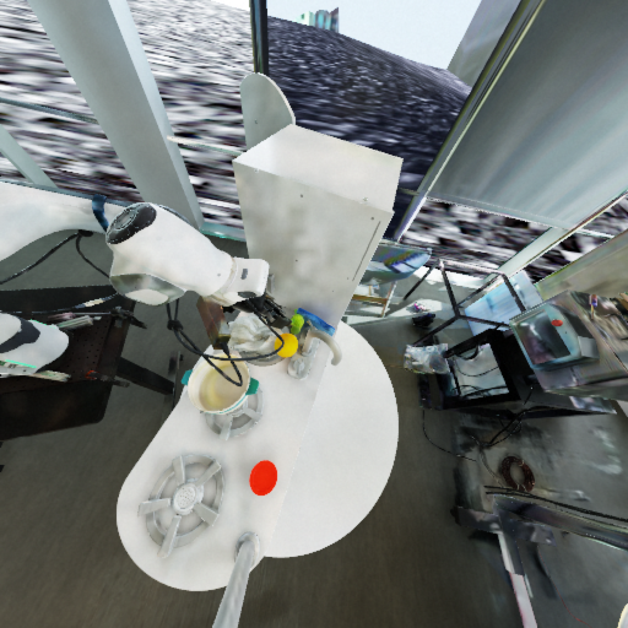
which is deeper the chair at pixel 402,261 or the surface at 288,390
Answer: The chair at pixel 402,261
dist the chair at pixel 402,261 to the surface at 269,256?
Answer: Approximately 119.4 centimetres
What's the depth to the surface at 537,344?
Answer: Approximately 101.1 centimetres
In this picture, how far from the camera is the surface at 269,256?
Answer: Approximately 47.8 centimetres
Does the camera see the surface at 432,366 at a greater distance than the surface at 17,188? Answer yes or no.
Answer: Yes
